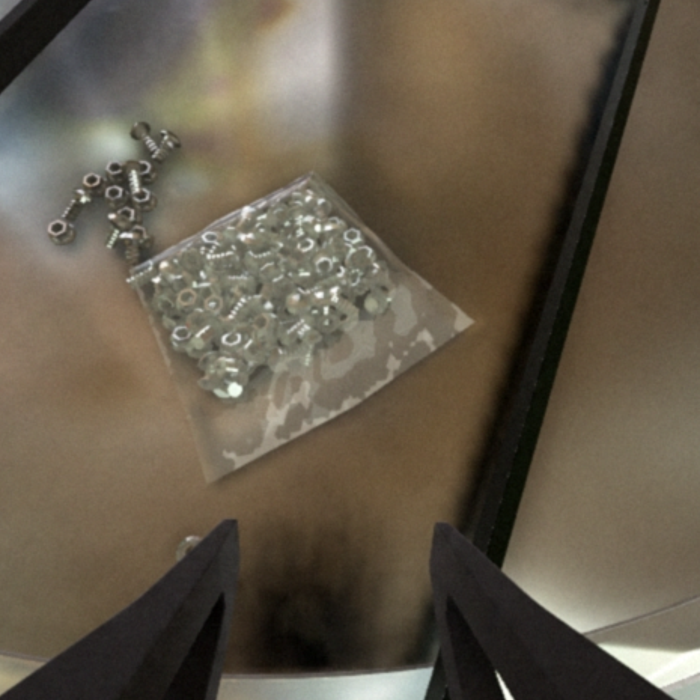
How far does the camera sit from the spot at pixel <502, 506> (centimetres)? 14.9 centimetres
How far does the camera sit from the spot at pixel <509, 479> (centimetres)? 15.3 centimetres
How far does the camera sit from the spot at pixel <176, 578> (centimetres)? 7.1 centimetres
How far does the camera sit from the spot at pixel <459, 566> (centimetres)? 8.2 centimetres
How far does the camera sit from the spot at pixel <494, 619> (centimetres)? 6.7 centimetres
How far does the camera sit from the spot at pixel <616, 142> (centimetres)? 21.1 centimetres
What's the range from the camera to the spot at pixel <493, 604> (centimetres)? 6.7 centimetres
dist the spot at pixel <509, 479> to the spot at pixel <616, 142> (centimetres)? 16.8 centimetres
